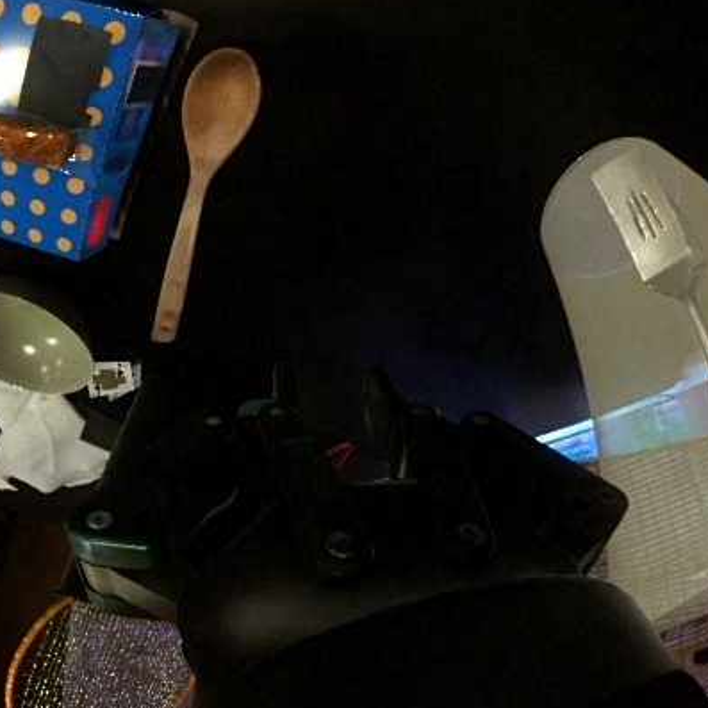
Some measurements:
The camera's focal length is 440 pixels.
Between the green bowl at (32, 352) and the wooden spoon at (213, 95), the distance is 35.3 centimeters.
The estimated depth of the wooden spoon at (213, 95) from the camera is 23.4 centimeters.
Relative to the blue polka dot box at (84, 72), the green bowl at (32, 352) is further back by 21.8 centimeters.
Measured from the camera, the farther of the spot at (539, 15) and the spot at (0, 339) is the spot at (0, 339).
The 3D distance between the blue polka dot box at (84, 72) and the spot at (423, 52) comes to 20.5 centimeters.
